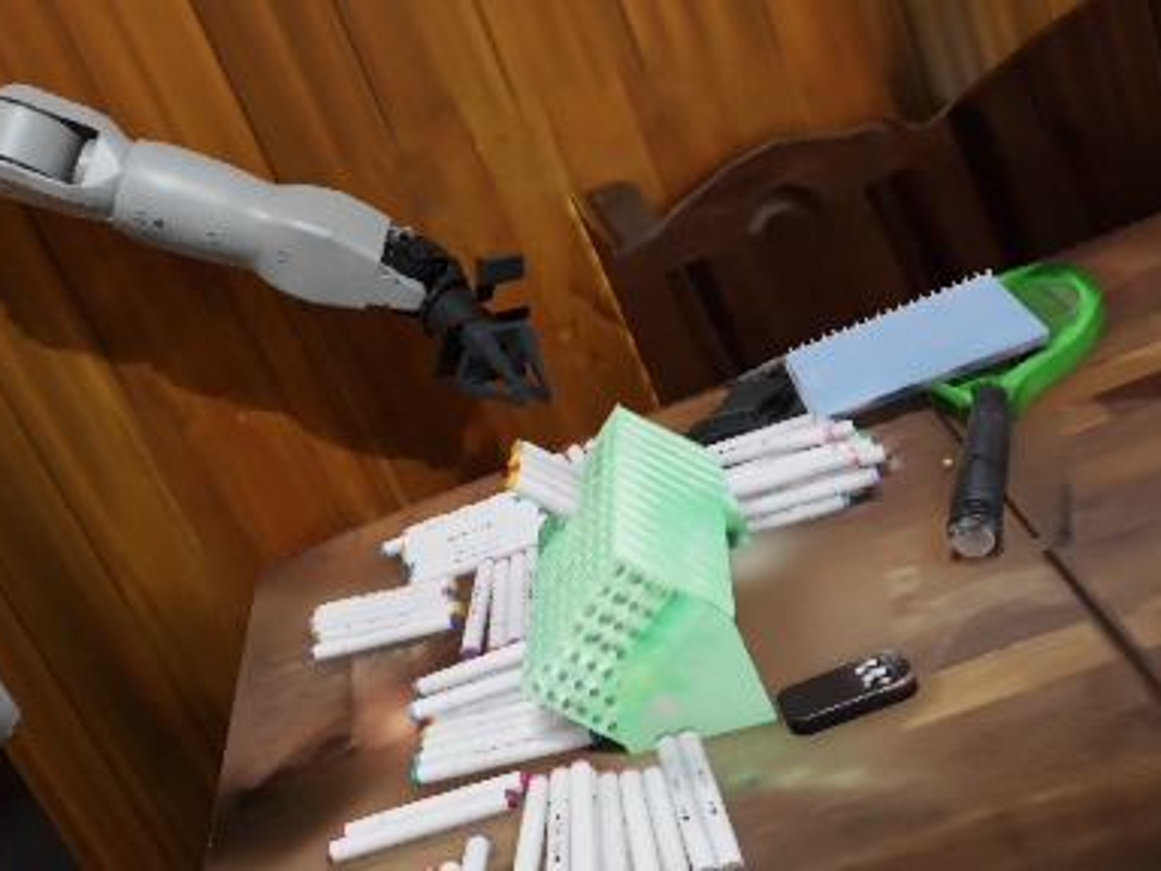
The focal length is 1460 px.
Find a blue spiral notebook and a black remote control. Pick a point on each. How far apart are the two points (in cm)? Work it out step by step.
Blue spiral notebook: at (860, 370), depth ≈ 135.6 cm
Black remote control: at (845, 688), depth ≈ 99.9 cm
Difference in the image plane ≈ 26.3 cm
Depth difference = 135.6 - 99.9 = 35.7 cm
Total distance = sqrt(difference in the image plane^2 + depth difference^2) = sqrt(26.3^2 + 35.7^2) = 44.3 cm
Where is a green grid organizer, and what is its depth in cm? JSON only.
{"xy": [612, 627], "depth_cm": 101.6}
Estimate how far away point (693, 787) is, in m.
0.981
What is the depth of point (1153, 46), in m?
1.520
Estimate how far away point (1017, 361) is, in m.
1.293
